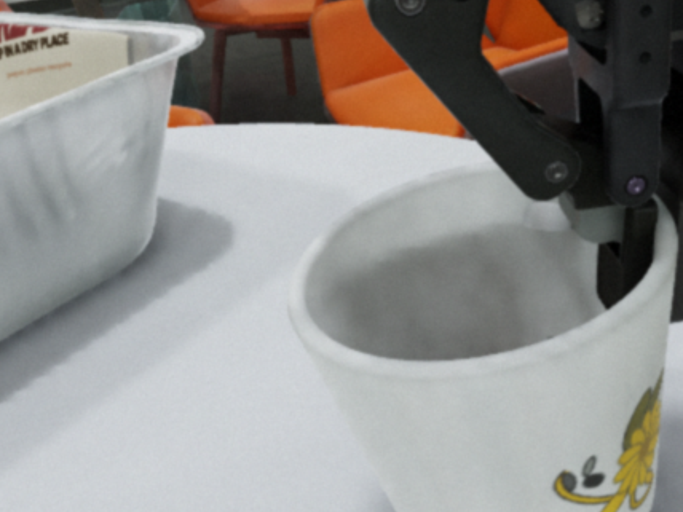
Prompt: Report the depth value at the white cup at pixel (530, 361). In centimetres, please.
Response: 14.1 cm

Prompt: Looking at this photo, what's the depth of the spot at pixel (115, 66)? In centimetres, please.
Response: 44.9 cm

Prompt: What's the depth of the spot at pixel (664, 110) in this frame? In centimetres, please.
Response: 17.5 cm

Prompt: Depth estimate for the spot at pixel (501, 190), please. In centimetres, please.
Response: 21.9 cm

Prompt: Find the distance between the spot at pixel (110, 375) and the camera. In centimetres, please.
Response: 34.4 cm

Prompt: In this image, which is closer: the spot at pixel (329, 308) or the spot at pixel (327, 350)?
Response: The spot at pixel (327, 350)

